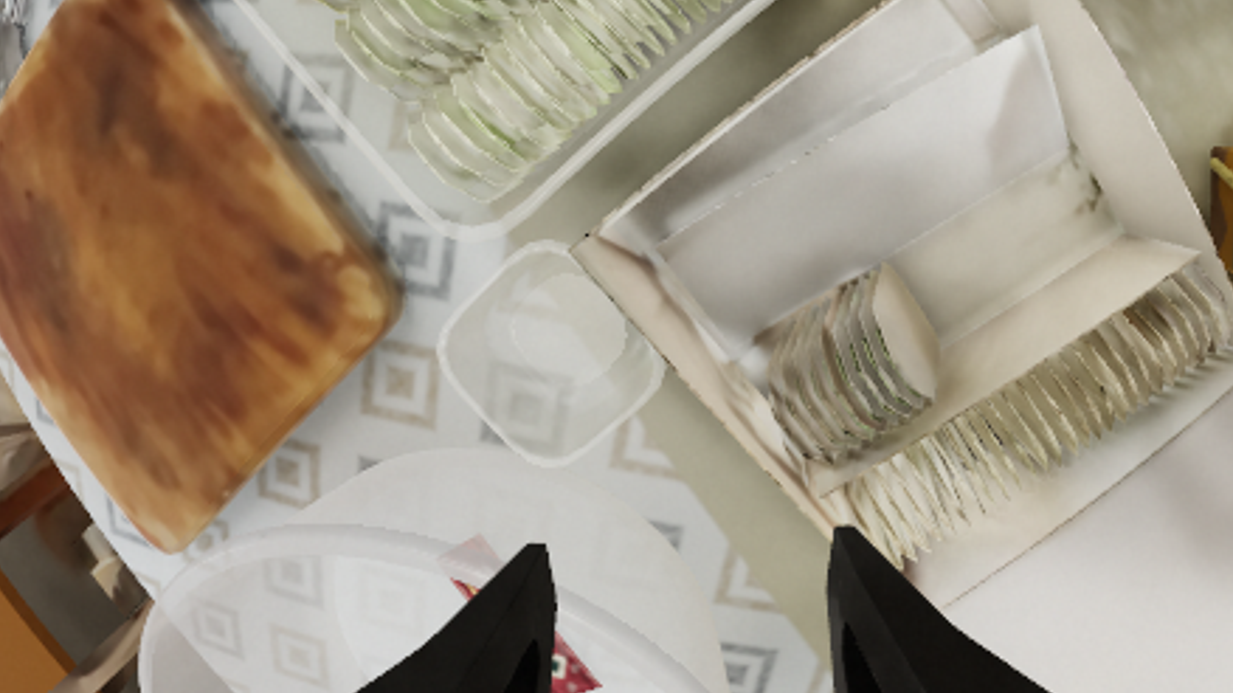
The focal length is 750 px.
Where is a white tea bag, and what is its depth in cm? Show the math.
Location: (919, 342)
Edge pixels: (878, 280), (937, 398)
Apparent size = √((937 − 878)² + (398 − 280)²) = 132 px
Real size ≈ 4.3 cm
Depth = focal length × real size ÷ apparent size = 750 × 4.3 ÷ 132 = 24.4 cm
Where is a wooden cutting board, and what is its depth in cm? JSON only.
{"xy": [178, 322], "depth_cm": 24.5}
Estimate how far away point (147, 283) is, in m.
0.24
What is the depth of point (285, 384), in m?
0.25
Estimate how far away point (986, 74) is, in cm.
21.5
